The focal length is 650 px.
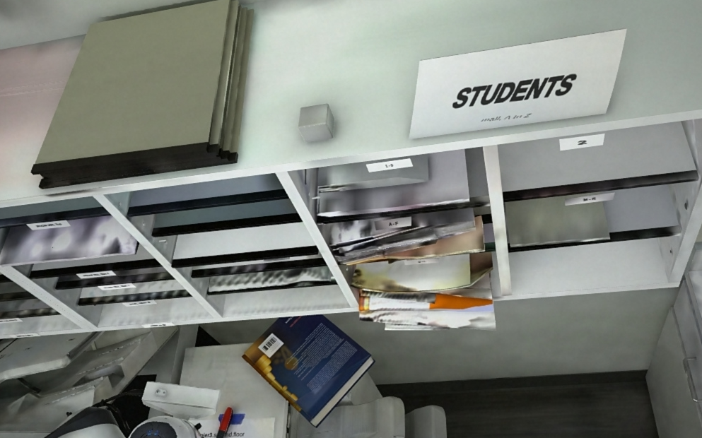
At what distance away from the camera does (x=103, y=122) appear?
0.821 m

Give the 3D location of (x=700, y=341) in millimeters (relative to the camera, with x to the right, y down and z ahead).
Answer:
(807, 283, 1481)

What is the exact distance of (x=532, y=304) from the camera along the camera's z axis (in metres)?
1.749

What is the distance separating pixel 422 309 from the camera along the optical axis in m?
1.035

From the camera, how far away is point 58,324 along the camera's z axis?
121.5cm

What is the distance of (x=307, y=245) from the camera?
0.933 meters

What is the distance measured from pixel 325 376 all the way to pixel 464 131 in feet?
2.766

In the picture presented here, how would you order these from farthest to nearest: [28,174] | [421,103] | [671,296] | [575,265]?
1. [671,296]
2. [575,265]
3. [28,174]
4. [421,103]

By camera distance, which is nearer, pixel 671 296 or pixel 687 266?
pixel 687 266

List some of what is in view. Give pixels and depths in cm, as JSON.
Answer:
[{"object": "envelope", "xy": [440, 246], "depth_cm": 89.4}, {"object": "white sign", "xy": [448, 83], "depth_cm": 68.5}, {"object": "blue book", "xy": [307, 379], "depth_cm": 141.6}]

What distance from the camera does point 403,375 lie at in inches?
88.88

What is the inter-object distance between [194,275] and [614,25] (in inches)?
27.57

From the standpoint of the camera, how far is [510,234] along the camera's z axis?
0.919m

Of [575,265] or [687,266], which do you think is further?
[687,266]

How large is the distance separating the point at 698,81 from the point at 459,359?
1.565m

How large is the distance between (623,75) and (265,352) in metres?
1.029

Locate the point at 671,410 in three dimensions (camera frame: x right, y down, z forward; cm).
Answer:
(91.0, 54.2, 182.4)

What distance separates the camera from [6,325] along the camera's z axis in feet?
4.086
